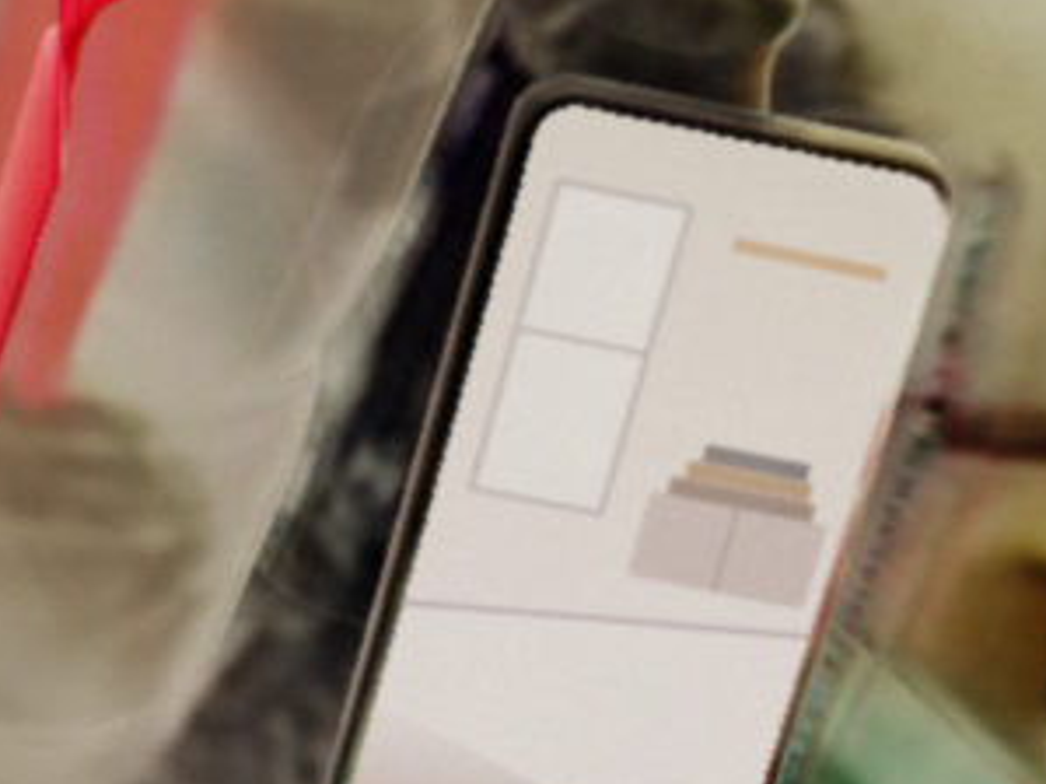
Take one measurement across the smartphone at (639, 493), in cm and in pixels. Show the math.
Actual span ≈ 7.5 cm
Edge pixels: (423, 433), (849, 552)
Span in pixels = sqrt((849 - 423)^2 + (552 - 433)^2) = 442 px
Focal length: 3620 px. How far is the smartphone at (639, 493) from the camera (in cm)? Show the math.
Depth = focal length * actual span / span in pixels = 3620 * 7.5 / 442 = 61.4 cm
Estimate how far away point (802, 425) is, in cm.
59.1
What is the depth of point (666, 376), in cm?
58.8
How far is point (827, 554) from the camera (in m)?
0.598
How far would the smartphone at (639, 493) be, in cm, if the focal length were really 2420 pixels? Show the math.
Depth = focal length * actual span / span in pixels = 2420 * 7.5 / 442 = 41.1 cm
